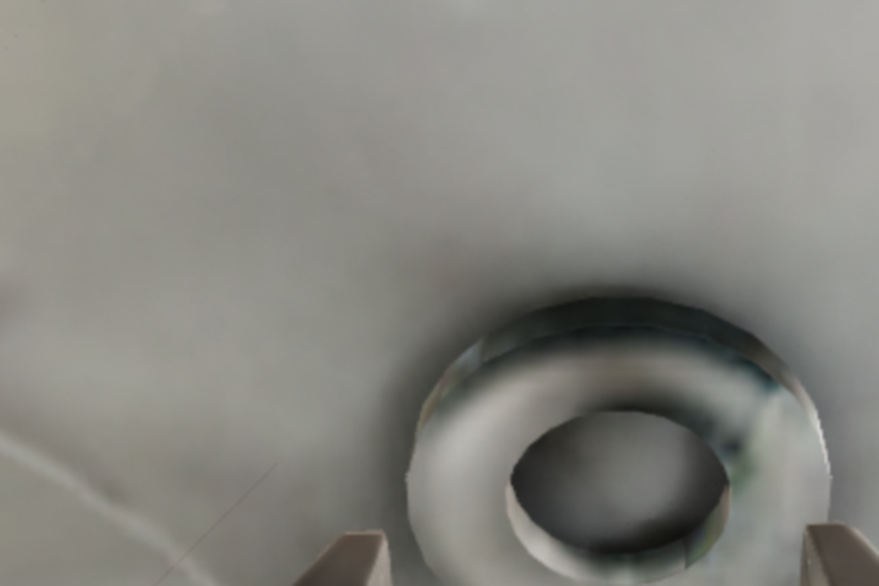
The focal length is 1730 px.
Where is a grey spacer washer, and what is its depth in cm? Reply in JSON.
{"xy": [457, 435], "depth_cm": 12.7}
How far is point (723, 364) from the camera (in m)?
0.124
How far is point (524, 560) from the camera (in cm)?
13.3
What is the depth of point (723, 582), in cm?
13.5
